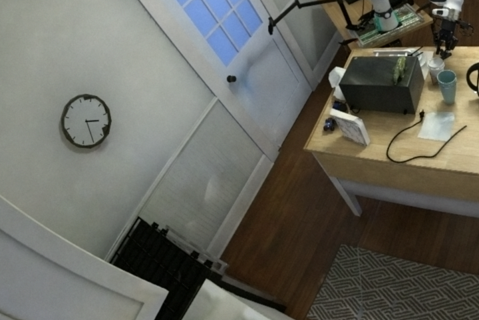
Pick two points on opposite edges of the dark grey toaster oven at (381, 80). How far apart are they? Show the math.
Physical span ≈ 30.6 cm
Edges: (379, 111), (384, 50)
Span in the image = √((384 - 379)² + (111 - 50)²) = 61 px
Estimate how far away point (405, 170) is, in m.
1.277
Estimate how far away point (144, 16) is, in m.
1.798
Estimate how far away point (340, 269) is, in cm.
189.4
